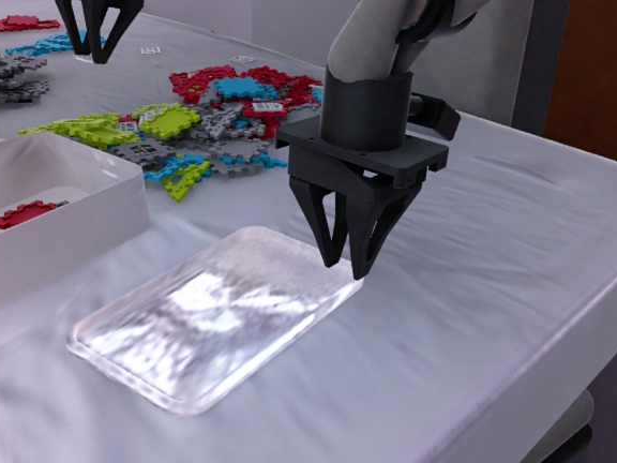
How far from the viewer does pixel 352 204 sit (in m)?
0.423

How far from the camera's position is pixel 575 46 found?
2018 mm

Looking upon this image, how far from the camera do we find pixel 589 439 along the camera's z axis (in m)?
1.261

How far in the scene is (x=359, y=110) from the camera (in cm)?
40.9

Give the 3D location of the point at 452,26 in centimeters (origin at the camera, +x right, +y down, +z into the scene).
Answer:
(8.2, -11.7, 38.2)

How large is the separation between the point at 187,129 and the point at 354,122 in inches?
14.65

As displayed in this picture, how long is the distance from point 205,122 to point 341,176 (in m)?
0.346

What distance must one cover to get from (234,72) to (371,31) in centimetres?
59.6

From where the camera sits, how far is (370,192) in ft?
1.356

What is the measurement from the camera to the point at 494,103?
0.891 m

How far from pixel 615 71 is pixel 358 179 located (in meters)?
1.822

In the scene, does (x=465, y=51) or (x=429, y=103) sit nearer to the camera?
(x=429, y=103)

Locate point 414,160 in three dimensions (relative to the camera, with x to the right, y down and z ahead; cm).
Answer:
(6.5, -4.4, 41.1)

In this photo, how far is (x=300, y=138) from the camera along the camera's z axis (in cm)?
43.5

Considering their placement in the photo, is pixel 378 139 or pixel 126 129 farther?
pixel 126 129

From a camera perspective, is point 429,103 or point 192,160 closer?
point 429,103

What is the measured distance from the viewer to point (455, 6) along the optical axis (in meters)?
0.366
